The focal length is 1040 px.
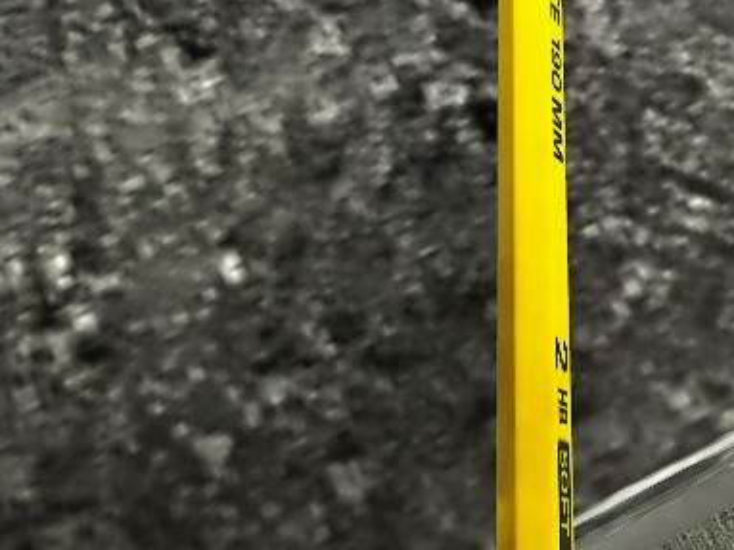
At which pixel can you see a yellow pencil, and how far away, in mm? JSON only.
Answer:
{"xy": [543, 504], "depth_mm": 100}

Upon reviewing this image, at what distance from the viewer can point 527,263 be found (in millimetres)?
109

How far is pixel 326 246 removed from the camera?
5.68 inches

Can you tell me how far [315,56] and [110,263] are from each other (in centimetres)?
4.2

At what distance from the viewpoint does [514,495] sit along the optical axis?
10.1cm

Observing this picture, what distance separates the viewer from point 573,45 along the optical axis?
0.15 m

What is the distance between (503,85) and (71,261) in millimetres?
66

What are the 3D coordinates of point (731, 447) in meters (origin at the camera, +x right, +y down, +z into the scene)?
(0.046, 0.022, 0.128)

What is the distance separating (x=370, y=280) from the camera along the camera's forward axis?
142 millimetres

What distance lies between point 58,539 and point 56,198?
0.154 feet

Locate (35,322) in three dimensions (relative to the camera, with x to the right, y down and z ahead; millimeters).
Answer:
(-44, 6, 146)

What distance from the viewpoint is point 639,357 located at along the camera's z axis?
0.13m

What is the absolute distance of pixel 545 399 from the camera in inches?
4.08

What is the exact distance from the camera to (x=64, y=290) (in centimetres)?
14.7
